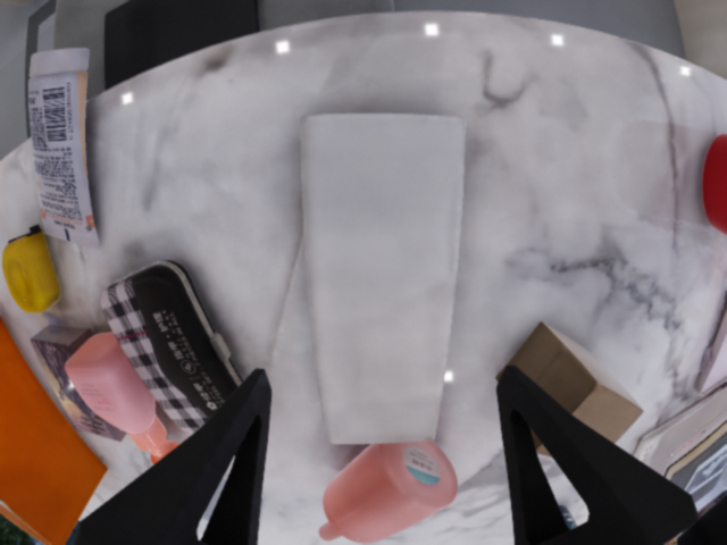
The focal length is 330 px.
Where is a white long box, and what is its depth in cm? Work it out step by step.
Pixel: (374, 318)
Endpoints: (306, 278), (456, 278)
Apparent size = 456 - 306 = 150 px
Real size ≈ 5.4 cm
Distance from the camera = focal length × real size / apparent size = 330 × 5.4 / 150 = 11.9 cm
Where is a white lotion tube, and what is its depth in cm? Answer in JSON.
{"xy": [67, 126], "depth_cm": 9.8}
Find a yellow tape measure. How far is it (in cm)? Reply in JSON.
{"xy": [33, 282], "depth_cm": 12.6}
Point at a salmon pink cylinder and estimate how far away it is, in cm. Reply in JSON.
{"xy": [364, 501], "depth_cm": 14.5}
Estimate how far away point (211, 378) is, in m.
0.143
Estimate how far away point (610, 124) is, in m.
0.118
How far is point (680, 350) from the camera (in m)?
0.169
